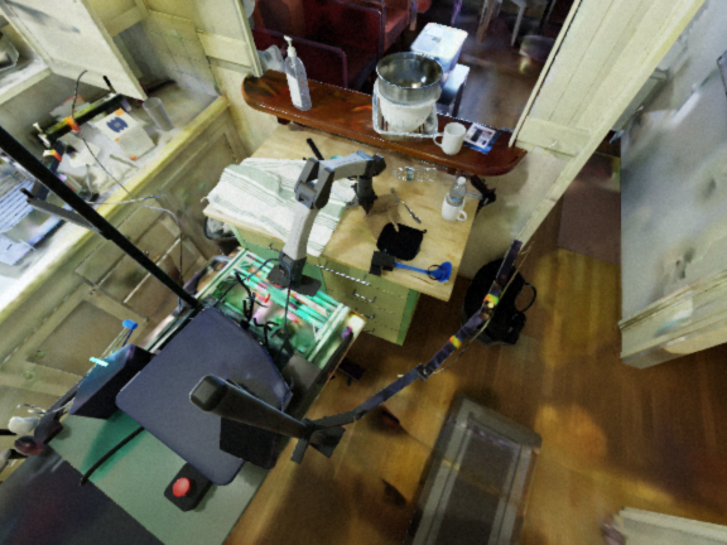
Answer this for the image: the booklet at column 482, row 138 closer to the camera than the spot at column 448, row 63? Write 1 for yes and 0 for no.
1
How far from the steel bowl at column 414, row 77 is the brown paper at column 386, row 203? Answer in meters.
About 0.5 m apart.
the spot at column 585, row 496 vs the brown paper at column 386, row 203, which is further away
The spot at column 585, row 496, by depth.
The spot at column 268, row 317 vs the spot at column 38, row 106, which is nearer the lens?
The spot at column 268, row 317 sits closer.
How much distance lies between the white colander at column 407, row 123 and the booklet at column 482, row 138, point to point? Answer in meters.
Looks like 0.3 m.
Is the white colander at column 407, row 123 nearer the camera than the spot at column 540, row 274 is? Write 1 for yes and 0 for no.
1
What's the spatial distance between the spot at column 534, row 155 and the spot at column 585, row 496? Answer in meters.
Straight line: 1.7 m.
